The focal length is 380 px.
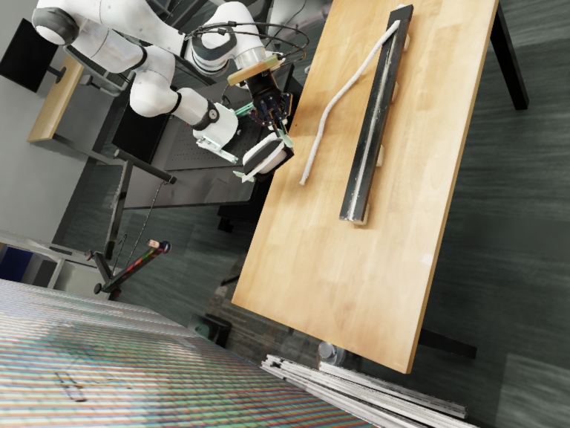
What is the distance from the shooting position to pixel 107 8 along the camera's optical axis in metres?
0.900

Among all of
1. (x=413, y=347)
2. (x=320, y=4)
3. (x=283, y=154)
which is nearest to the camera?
(x=413, y=347)

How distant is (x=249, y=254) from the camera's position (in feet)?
4.132

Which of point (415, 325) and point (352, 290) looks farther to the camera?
point (352, 290)

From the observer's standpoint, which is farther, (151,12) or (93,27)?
(93,27)

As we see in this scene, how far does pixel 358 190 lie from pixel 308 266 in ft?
0.850

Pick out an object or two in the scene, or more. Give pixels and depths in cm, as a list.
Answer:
- white rope (375,48): 113.2 cm
- black grooved bar (365,155): 103.7 cm
- headset (253,162): 109.3 cm

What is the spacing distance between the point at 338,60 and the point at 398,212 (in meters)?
0.639

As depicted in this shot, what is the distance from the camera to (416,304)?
2.824 feet

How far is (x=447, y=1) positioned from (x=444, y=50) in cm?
17.3

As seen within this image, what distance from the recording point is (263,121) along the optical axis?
1.035 m

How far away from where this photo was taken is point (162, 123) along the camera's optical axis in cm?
197.7

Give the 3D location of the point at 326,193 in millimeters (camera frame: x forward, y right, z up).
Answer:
(1142, 124, 61)

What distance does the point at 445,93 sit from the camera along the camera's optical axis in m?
1.002

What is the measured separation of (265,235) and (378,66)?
0.618 m

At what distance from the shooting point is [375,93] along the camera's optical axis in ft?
3.548

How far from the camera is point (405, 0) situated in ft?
3.977

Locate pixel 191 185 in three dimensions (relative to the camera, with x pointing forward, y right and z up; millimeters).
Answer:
(1630, -399, 122)
